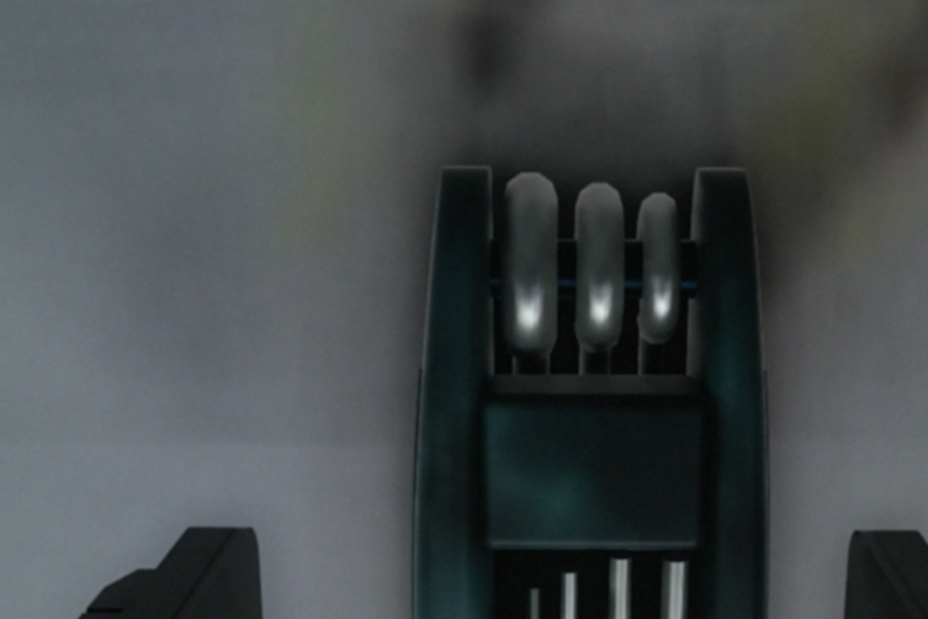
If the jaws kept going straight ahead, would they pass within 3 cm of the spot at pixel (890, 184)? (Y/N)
N.
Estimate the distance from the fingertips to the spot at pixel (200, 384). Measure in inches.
That's about 2.1 in.
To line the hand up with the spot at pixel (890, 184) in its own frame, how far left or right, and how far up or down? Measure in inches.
Move 1.6 in right and 1.8 in up.
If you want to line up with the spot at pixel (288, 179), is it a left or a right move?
My answer: left.
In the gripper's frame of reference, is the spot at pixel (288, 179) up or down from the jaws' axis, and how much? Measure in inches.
It's 1.8 in up in the gripper's frame.
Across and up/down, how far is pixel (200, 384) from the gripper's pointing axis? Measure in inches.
It's 1.8 in left and 0.8 in up.
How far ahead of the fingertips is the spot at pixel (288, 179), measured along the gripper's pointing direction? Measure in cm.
It's 2.2 cm.
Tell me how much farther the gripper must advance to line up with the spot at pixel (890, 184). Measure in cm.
About 2.3 cm along the axis.
